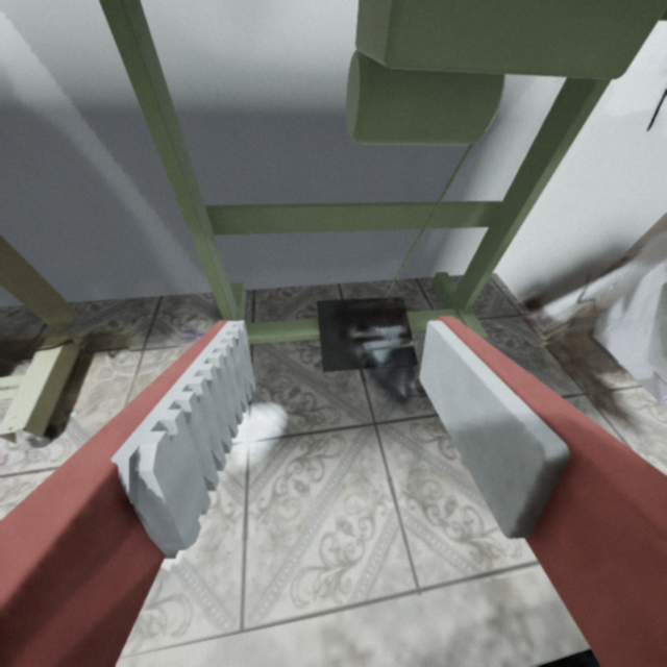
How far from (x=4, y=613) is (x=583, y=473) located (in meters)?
0.053

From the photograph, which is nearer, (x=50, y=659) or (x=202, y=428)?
(x=50, y=659)

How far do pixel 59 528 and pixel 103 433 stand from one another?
1.2cm

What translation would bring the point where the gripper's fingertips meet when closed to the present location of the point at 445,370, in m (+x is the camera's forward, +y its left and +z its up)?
(-0.013, -0.023, -0.003)

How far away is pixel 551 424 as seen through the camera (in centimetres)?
3.5

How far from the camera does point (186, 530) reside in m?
0.038

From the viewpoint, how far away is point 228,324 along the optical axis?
0.211 ft

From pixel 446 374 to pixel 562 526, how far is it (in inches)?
1.15

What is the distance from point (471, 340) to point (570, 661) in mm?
667

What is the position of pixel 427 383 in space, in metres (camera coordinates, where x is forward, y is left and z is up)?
(0.069, -0.024, -0.013)

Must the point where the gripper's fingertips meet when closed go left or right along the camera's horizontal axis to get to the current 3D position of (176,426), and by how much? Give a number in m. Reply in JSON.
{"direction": "left", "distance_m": 0.022}

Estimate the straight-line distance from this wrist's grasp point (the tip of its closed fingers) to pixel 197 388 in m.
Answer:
0.037

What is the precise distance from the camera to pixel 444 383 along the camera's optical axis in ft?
0.194

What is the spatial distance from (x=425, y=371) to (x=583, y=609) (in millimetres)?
45

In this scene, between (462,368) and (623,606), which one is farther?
(462,368)

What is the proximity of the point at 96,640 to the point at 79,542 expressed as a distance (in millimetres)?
11

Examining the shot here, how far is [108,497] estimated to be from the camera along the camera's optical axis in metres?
0.029

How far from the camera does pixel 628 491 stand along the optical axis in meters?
0.026

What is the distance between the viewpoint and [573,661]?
0.396 m

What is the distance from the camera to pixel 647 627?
0.024 metres

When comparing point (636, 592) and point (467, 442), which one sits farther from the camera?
point (467, 442)

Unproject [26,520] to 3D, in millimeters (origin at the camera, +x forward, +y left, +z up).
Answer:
(24, 28, -17)

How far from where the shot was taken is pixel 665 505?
25mm

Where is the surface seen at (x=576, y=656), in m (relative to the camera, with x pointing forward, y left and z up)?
(0.400, -0.359, -0.476)
